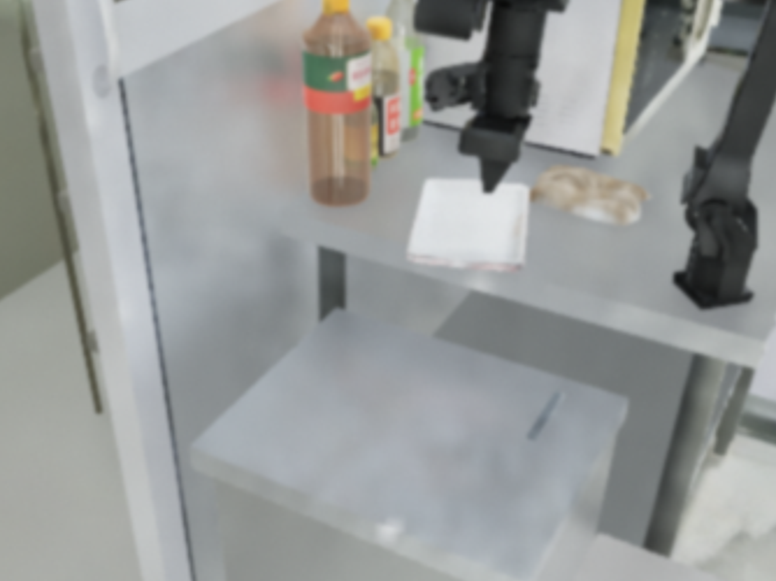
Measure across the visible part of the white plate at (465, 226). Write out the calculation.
Actual size ≈ 13.5 cm
Opposite edges: (416, 216), (526, 225)
Size in the image = √((526 − 416)² + (225 − 216)²) = 110 px
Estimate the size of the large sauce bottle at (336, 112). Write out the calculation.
Actual size ≈ 23.4 cm
Opposite edges: (336, 13), (336, 206)
Size in the image = 206 − 13 = 193 px
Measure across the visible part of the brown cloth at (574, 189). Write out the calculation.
Actual size ≈ 14.1 cm
Opposite edges: (537, 178), (638, 209)
Size in the image = √((638 − 537)² + (209 − 178)²) = 106 px
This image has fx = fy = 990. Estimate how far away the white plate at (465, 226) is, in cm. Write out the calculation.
Depth = focal length × actual size / size in the image = 990 × 13.5 / 110 = 121.5 cm
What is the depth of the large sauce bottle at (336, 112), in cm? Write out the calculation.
Depth = focal length × actual size / size in the image = 990 × 23.4 / 193 = 120.0 cm
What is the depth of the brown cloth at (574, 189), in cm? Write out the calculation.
Depth = focal length × actual size / size in the image = 990 × 14.1 / 106 = 131.7 cm
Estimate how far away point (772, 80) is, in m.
0.938
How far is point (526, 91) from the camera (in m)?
1.021
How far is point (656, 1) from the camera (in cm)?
125.3
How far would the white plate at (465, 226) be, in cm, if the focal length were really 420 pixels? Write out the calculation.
Depth = focal length × actual size / size in the image = 420 × 13.5 / 110 = 51.5 cm
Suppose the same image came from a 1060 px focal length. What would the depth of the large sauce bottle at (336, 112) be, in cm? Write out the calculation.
Depth = focal length × actual size / size in the image = 1060 × 23.4 / 193 = 128.5 cm
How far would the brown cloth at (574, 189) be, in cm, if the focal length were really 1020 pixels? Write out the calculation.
Depth = focal length × actual size / size in the image = 1020 × 14.1 / 106 = 135.7 cm
